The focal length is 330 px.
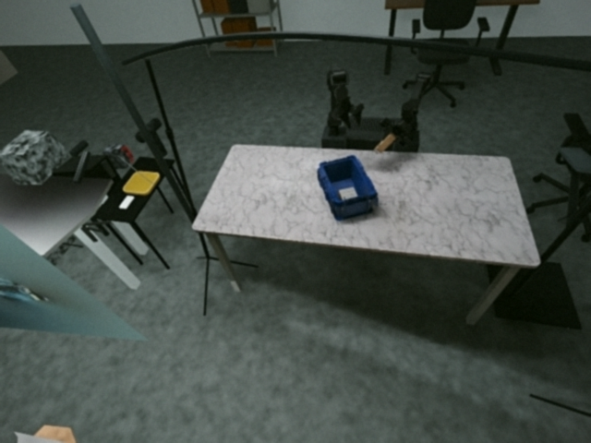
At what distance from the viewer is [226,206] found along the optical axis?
1760mm

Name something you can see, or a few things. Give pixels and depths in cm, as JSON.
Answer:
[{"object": "blue storage crate", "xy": [337, 171], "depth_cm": 173.1}]

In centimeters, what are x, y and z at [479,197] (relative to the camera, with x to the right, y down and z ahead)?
(91.5, -12.2, 162.2)

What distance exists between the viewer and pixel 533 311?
6.399 ft

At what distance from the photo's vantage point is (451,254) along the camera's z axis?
1435 millimetres

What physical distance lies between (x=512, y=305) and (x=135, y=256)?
253.9 cm

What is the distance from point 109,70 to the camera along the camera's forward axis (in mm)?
1655

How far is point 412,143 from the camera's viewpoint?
1.93 meters

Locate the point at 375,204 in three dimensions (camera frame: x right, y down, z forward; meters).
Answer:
(0.392, -0.084, 1.602)

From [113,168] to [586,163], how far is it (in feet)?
8.86

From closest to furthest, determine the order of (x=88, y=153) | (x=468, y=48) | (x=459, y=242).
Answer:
(x=468, y=48)
(x=459, y=242)
(x=88, y=153)

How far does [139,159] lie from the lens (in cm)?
235.5

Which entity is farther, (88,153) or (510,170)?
(88,153)

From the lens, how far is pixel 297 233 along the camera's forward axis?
1592 mm

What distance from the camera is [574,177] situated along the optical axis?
165.7 centimetres

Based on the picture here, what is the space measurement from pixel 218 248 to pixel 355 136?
45.28 inches

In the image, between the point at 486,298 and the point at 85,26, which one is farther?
the point at 486,298

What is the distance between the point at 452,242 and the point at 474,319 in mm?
727
